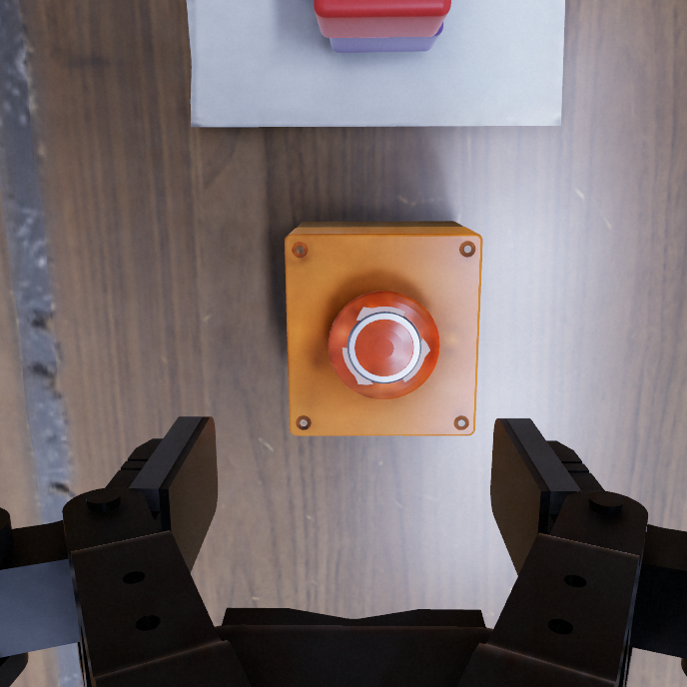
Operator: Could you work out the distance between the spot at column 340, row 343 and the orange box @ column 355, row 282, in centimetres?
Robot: 2.4 cm or so.
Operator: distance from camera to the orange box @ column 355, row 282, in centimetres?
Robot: Looks like 25.7 cm.
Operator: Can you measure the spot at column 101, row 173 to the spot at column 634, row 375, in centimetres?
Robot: Best guess: 25.7 cm.
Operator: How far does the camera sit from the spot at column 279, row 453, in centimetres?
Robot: I'd estimate 34.2 cm.
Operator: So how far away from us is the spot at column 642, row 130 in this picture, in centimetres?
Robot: It's about 30.4 cm away.
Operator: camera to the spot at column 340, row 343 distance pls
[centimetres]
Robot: Approximately 24.9 cm.
